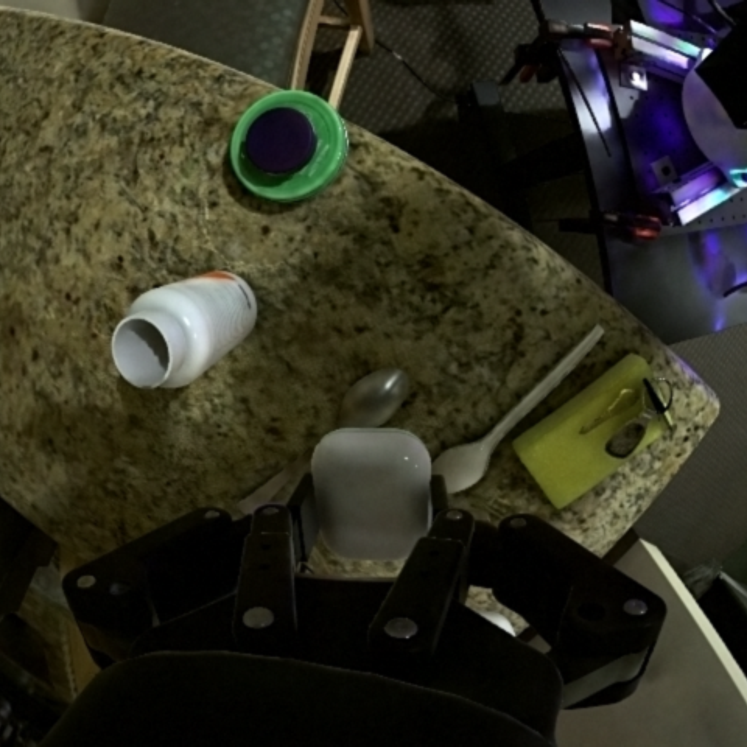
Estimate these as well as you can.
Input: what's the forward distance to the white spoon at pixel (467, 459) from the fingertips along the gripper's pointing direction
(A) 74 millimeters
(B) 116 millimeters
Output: B
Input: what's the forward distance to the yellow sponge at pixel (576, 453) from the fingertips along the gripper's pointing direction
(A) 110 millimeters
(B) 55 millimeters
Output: A
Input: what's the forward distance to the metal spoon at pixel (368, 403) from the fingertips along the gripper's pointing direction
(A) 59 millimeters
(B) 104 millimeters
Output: B
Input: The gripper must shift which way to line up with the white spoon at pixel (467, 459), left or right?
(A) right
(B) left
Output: A
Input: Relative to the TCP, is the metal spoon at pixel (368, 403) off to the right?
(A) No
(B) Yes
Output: A
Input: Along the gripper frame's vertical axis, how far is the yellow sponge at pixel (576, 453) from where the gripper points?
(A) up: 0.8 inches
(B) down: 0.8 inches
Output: B
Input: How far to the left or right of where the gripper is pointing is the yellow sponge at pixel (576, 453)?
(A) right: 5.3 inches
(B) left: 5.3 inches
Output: A
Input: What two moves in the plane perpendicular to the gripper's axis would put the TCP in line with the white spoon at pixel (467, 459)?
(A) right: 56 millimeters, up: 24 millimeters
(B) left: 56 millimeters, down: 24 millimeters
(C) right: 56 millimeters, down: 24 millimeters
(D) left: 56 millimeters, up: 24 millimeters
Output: C
